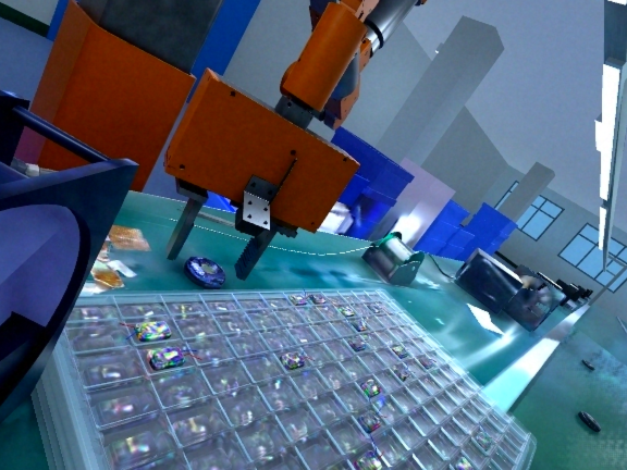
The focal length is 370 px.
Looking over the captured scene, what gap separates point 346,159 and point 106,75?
33.9cm

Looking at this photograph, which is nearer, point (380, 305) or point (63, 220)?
point (63, 220)

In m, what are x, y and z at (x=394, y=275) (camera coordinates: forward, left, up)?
(0.722, -0.162, -0.081)

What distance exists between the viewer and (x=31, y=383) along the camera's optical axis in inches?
7.94

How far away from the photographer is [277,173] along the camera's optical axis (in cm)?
34.2

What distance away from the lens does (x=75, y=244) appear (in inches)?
6.76

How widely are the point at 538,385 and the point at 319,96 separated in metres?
0.79

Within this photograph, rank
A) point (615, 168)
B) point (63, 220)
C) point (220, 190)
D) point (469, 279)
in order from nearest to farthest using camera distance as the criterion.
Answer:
point (63, 220) < point (220, 190) < point (469, 279) < point (615, 168)

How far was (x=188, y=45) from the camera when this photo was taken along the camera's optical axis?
51.8 cm

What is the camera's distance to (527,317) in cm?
109.5

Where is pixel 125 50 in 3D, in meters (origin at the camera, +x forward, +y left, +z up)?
(0.473, 0.232, 0.230)

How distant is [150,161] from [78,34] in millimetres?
178

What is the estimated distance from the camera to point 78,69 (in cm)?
46.4

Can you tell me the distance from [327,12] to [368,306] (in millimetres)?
361

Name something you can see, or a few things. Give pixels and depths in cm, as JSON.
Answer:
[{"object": "small multicoloured block", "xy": [158, 361], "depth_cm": 24.6}]

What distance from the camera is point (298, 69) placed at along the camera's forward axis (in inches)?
12.40

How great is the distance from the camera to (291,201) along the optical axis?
363mm

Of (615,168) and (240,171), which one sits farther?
(615,168)
